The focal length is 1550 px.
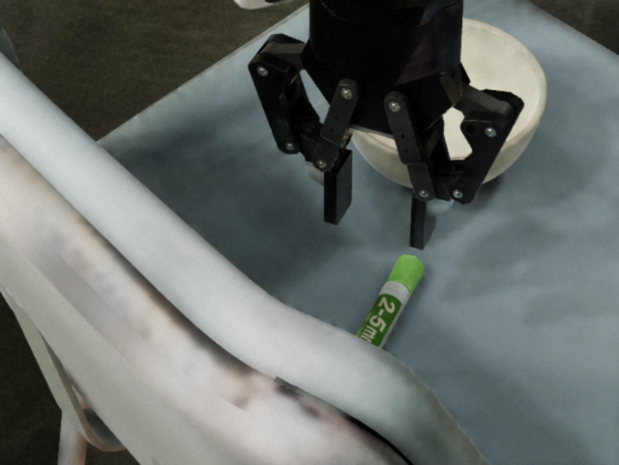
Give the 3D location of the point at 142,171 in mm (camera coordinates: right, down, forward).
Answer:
(-106, -38, 979)

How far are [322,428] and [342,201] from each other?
13.87 inches

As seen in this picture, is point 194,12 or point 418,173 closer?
point 418,173

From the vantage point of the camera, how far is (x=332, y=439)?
494 mm

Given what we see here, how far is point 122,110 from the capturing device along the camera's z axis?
2.003 meters

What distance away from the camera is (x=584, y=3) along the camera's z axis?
2.154 m

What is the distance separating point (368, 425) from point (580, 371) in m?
0.386

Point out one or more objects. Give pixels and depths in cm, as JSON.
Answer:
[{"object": "green marker", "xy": [391, 300], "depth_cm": 89.8}]

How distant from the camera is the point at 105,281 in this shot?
0.520 meters

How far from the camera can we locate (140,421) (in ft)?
2.159

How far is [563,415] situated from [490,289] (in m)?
0.103

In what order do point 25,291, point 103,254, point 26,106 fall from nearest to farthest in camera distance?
point 103,254
point 26,106
point 25,291

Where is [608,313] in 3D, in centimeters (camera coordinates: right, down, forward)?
(17.4, 4.7, 89.9)

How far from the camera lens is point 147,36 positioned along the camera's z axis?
211.8 cm

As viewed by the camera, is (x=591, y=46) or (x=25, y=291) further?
(x=591, y=46)

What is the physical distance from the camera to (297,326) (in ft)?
1.630

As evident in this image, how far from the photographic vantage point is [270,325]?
49.7cm

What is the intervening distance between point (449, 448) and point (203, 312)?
99mm
